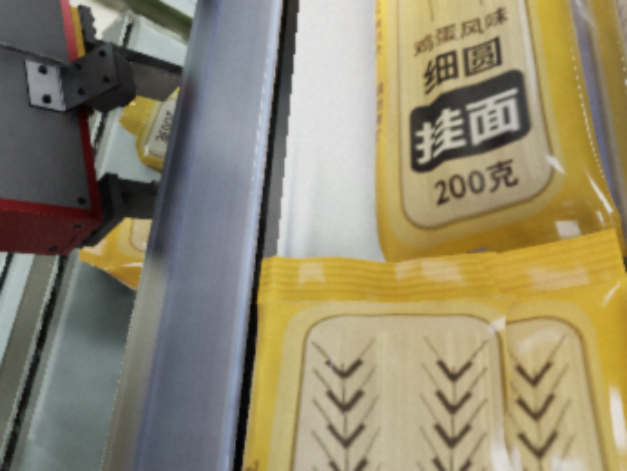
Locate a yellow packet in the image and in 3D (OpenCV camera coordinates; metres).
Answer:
[372,408], at (0.015, 0.043, 0.190)

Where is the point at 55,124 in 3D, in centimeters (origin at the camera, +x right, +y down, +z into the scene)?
(-13.1, -5.7, 41.6)

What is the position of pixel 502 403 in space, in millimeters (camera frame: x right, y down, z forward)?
(47, 42, 188)

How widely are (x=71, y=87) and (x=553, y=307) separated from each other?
304 millimetres

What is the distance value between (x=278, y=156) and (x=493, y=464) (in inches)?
5.49

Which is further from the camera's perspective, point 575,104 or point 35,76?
point 35,76

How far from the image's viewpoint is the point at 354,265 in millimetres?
239

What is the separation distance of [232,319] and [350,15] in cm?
17.6

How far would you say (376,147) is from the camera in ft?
0.991

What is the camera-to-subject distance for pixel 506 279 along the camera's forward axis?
0.738 ft

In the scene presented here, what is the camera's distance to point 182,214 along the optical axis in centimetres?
26.0

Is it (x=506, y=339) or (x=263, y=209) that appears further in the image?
(x=263, y=209)

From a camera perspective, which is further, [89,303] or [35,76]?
[89,303]

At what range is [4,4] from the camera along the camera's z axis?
430 millimetres

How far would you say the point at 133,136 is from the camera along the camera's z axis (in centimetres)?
64.5

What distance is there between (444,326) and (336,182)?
9.7cm

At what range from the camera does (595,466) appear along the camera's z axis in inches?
6.82

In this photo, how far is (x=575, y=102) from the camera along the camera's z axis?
262 millimetres
